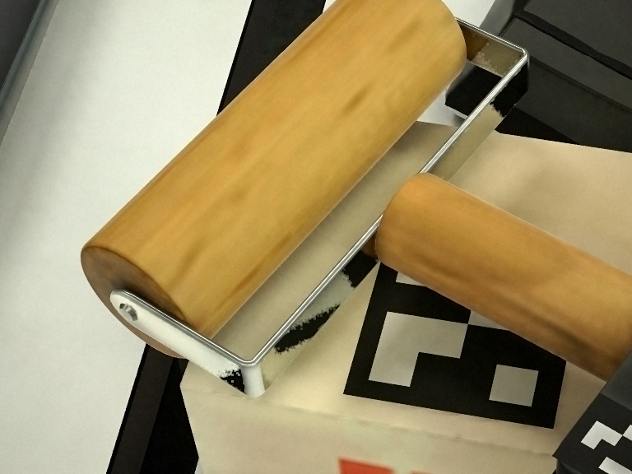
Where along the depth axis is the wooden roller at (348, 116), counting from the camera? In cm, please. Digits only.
43.3

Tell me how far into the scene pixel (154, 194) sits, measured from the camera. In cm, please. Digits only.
41.7

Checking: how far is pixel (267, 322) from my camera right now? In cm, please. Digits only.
43.7

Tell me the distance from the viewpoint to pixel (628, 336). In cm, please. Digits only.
38.5

